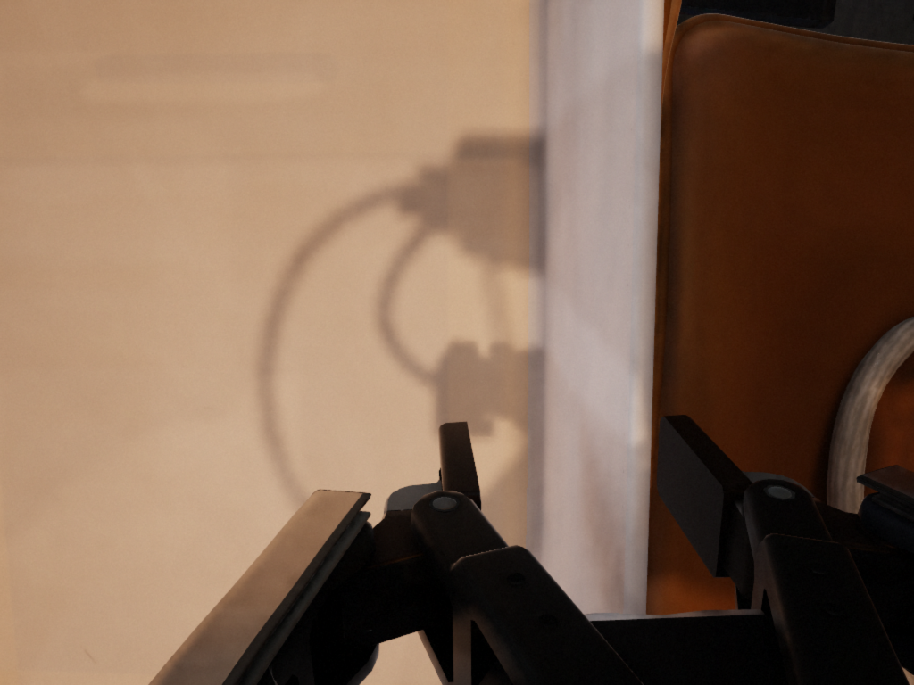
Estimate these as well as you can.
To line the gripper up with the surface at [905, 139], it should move 18.0 cm right and 7.6 cm up.
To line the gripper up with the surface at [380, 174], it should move 5.4 cm left and 6.2 cm up.
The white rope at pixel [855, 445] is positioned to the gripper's right.
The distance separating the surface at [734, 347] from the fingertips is 14.9 cm.
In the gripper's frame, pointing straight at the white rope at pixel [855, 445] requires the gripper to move down.
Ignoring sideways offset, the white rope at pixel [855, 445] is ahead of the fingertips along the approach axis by 10.5 cm.
